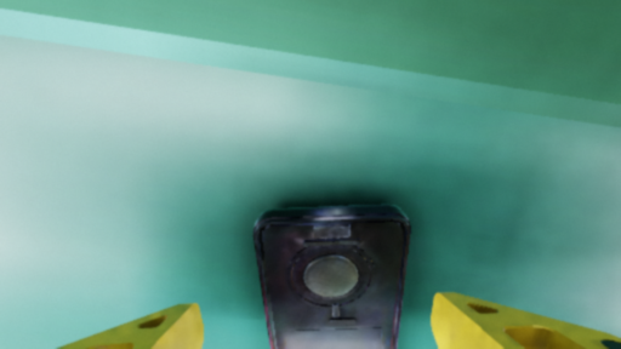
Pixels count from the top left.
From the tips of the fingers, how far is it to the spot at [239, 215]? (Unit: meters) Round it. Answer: About 0.04m
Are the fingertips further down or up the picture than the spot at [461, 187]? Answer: Down
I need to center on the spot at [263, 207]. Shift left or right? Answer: Left
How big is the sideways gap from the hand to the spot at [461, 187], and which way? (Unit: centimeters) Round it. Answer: 4cm to the right
